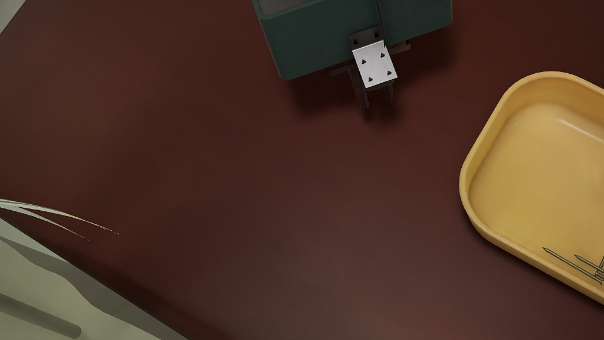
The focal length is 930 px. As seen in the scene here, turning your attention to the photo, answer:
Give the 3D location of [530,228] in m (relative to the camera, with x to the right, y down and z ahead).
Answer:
(0.207, 0.053, 0.838)

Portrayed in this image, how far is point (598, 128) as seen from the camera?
854 millimetres

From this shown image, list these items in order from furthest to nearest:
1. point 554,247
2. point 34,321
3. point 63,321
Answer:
point 63,321 > point 34,321 > point 554,247

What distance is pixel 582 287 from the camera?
2.565 feet

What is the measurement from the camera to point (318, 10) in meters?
0.71

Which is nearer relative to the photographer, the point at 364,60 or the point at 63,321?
the point at 364,60

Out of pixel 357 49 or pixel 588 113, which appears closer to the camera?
pixel 357 49

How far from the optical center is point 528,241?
83.5cm

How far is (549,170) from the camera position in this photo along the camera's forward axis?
85.2 centimetres

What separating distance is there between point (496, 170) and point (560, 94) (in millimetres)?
90

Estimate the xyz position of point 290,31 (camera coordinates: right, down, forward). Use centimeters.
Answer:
(-0.9, -10.8, 72.5)

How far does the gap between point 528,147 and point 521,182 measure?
0.114ft

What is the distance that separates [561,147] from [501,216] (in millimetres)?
87

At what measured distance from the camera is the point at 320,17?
0.72 m

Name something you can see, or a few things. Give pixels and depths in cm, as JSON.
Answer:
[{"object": "nail", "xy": [590, 274], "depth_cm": 81.7}]

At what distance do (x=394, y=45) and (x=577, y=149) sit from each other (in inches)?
8.37

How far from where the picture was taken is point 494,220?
84.3 centimetres

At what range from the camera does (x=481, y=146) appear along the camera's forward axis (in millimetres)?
813
